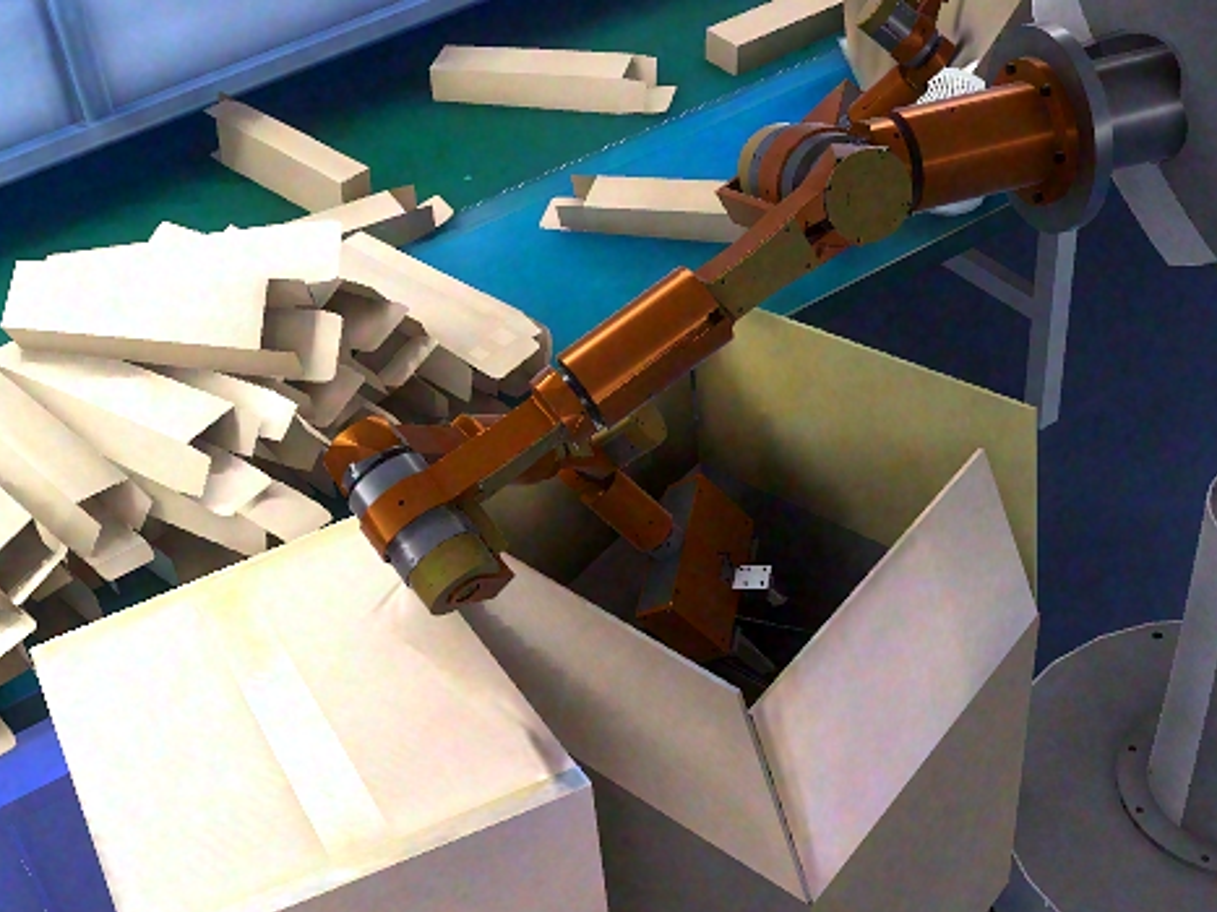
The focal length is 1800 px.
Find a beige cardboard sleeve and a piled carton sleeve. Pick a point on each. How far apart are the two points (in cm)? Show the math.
Beige cardboard sleeve: pixel (256, 155), depth: about 224.2 cm
Piled carton sleeve: pixel (11, 433), depth: about 165.7 cm
Difference across the image: about 37.6 cm
Depth difference = 224.2 - 165.7 = 58.5 cm
Straight-line distance = sqrt(difference across the image^2 + depth difference^2) = sqrt(37.6^2 + 58.5^2) = 69.5 cm
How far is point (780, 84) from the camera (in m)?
2.333
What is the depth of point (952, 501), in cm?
154.1
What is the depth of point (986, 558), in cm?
159.4
